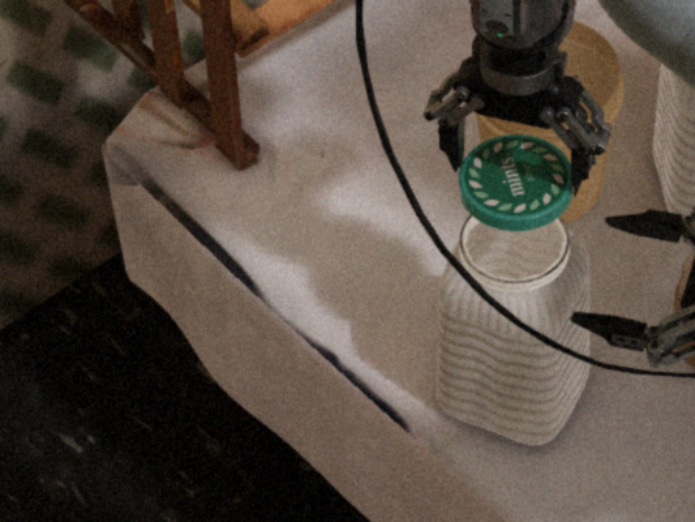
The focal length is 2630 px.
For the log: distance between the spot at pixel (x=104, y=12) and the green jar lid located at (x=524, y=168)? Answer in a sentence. The distance of the spot at pixel (x=104, y=12) from the green jar lid located at (x=524, y=168) is about 0.62 meters.
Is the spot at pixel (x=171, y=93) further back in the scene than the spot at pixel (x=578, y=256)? Yes.
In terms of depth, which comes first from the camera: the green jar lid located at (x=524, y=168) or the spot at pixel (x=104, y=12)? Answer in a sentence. Comparing the green jar lid located at (x=524, y=168) and the spot at pixel (x=104, y=12), the smaller distance from the camera belongs to the green jar lid located at (x=524, y=168).
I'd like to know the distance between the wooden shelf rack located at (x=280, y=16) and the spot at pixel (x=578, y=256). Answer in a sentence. The real-world distance between the wooden shelf rack located at (x=280, y=16) and the spot at pixel (x=578, y=256) is approximately 0.39 meters.
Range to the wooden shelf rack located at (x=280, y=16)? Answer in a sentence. The depth at the wooden shelf rack located at (x=280, y=16) is 2.28 meters.
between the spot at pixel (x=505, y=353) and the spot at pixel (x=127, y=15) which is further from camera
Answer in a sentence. Depth comparison of the spot at pixel (x=505, y=353) and the spot at pixel (x=127, y=15): the farther is the spot at pixel (x=127, y=15).
